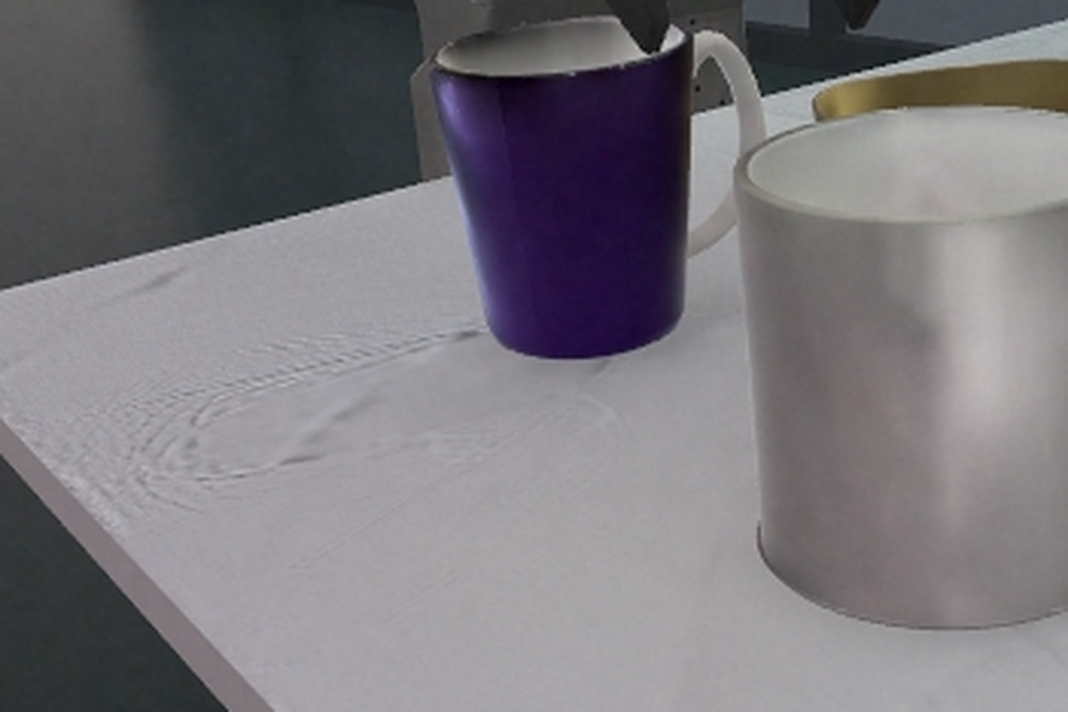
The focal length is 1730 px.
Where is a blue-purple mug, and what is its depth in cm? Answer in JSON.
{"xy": [613, 202], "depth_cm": 48.9}
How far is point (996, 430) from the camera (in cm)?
34.1
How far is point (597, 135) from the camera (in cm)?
47.9
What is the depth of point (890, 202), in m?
0.408
